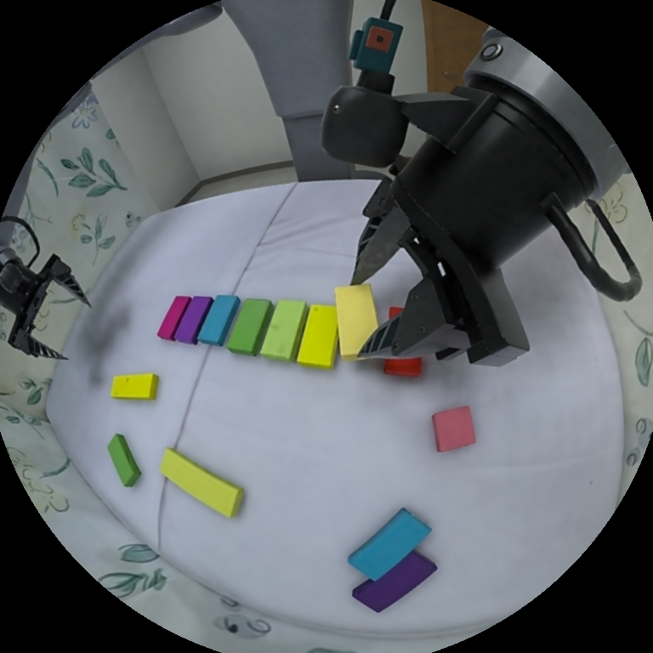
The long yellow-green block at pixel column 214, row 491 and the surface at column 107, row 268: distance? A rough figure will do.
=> 62 cm
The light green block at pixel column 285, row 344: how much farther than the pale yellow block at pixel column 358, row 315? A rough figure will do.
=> 4 cm
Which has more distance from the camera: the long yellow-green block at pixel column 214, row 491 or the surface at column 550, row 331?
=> The surface at column 550, row 331
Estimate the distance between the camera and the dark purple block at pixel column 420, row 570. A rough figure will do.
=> 10 cm
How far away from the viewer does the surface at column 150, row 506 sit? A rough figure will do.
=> 15 cm
